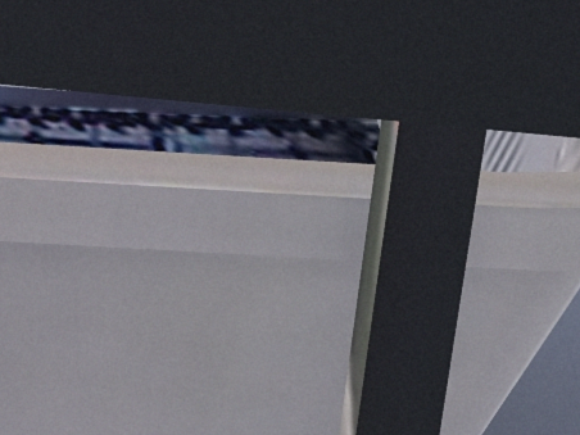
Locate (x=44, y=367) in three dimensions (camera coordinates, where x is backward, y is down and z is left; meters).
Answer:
(-0.638, 0.034, 0.056)

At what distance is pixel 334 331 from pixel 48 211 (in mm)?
84

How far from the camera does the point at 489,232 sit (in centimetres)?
59.2

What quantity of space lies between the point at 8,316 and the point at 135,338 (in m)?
0.029

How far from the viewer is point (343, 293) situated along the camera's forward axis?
2.047ft

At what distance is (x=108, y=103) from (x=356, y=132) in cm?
7.3

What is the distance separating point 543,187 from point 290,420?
95 millimetres

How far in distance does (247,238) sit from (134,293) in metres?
0.044

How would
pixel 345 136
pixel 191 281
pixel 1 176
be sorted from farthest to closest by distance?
pixel 345 136
pixel 191 281
pixel 1 176

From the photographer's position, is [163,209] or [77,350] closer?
[163,209]

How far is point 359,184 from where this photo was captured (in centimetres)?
59.1

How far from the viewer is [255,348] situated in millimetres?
636

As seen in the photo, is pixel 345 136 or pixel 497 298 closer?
pixel 497 298

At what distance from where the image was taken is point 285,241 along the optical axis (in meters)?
0.588

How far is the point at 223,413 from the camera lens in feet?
2.140

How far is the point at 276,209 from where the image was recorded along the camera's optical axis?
0.585 m

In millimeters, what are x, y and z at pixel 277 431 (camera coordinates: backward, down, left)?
(-658, 50, 3)

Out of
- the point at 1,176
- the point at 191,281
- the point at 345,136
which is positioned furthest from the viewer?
the point at 345,136

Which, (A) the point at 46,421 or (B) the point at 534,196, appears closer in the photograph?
(B) the point at 534,196

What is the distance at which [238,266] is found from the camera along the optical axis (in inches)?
24.24

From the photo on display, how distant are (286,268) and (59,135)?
20.2 cm

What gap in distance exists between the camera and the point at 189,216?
1.916ft

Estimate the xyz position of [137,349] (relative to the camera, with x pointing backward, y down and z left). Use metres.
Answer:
(-0.634, 0.030, 0.034)
